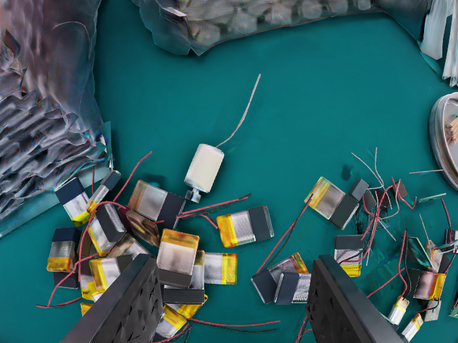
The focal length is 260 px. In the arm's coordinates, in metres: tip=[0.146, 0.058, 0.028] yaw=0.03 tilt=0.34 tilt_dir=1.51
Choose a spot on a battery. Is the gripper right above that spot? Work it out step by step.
Battery: at (167, 203)
Where the gripper would land: (232, 258)
Gap right in the image ≈ -0.038 m
Gap up in the image ≈ 0.032 m
Image right, in the arm's axes = (cos(yaw), sin(yaw)) = (cos(0.03), sin(0.03)) = (1.000, 0.030)
Image up, in the arm's axes = (-sin(yaw), cos(yaw)) = (-0.030, 1.000)
Move = gap right × image right + gap up × image up = -0.038 × (1.000, 0.030) + 0.032 × (-0.030, 1.000) = (-0.039, 0.031) m
Target = tip + move = (0.146, 0.058) + (-0.039, 0.031) = (0.107, 0.089) m
Length of the move = √((-0.039)² + 0.031²) = 0.050 m
Lined up (within 0.02 m)? 0.050 ≥ 0.02, so no
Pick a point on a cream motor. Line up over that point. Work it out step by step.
Cream motor: at (205, 159)
Where the gripper would land: (232, 258)
Gap right in the image ≈ -0.014 m
Gap up in the image ≈ 0.056 m
Image right, in the arm's axes = (cos(yaw), sin(yaw)) = (cos(0.03), sin(0.03)) = (1.000, 0.030)
Image up, in the arm's axes = (-sin(yaw), cos(yaw)) = (-0.030, 1.000)
Move = gap right × image right + gap up × image up = -0.014 × (1.000, 0.030) + 0.056 × (-0.030, 1.000) = (-0.016, 0.056) m
Target = tip + move = (0.146, 0.058) + (-0.016, 0.056) = (0.130, 0.114) m
Length of the move = √((-0.016)² + 0.056²) = 0.058 m
Lined up already (within 0.02 m)? 0.058 ≥ 0.02, so no
